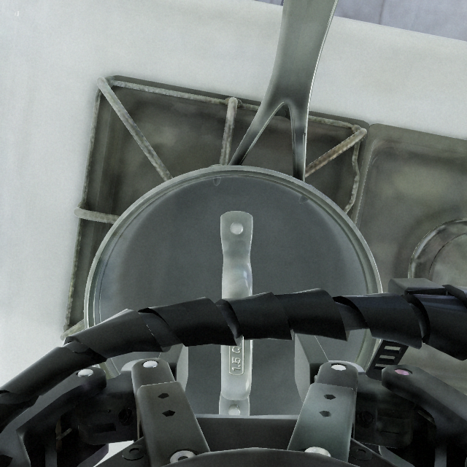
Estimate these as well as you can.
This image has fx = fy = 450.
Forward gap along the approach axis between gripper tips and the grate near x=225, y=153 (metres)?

0.154 m

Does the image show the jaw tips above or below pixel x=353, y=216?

below

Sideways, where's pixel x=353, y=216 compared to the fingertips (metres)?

right by 0.096 m

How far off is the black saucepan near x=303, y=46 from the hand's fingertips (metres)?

0.151 m

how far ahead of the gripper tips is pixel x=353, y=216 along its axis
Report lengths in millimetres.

187 mm

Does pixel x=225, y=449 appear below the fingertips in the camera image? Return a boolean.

true

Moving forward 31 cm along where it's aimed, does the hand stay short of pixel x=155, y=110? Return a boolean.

false

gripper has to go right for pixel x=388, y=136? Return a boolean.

true

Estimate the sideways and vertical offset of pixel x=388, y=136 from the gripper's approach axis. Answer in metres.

right by 0.124 m, then up by 0.111 m

